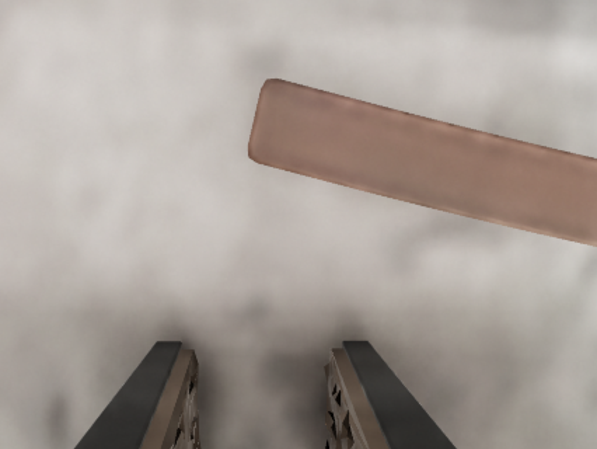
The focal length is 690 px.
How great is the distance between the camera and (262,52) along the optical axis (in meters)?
0.102

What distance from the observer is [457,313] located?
10.8 cm

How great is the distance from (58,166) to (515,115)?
70 mm

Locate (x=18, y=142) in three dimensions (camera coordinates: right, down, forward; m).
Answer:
(-0.042, -0.012, 0.102)

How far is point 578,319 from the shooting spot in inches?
4.30

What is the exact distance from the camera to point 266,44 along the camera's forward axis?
0.102 m

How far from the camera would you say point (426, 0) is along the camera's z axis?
0.337 feet

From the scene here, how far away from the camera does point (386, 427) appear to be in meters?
0.073

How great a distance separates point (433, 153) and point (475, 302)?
2.4 cm

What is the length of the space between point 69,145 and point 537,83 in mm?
71

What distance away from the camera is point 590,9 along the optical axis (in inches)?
4.10

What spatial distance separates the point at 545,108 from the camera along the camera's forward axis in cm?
10.5

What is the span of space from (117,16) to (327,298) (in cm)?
5.3

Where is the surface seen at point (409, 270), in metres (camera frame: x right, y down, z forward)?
(0.017, 0.007, 0.107)

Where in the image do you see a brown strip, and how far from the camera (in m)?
[285, 122], 0.101 m
